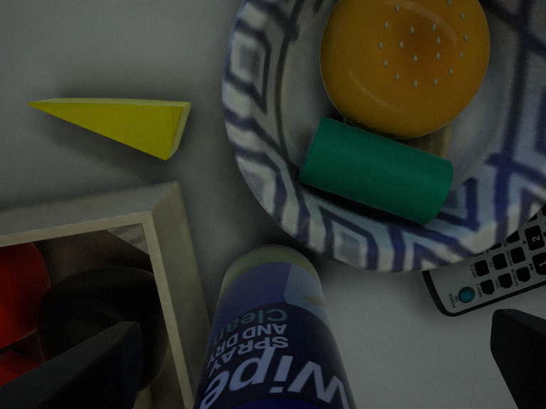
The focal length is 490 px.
[request] Let me check the distance from the yellow block at <155, 127> to the green block at <377, 186>. Report lengths in cm. Digits only.
[reply] 9.6
[request] distance from camera to the green block at <377, 186>, in cm? Digits only.
[reply] 20.2
[request] I want to know how far the yellow block at <155, 127> is from the camera. Report lengths in cm. Digits only.
[reply] 20.3
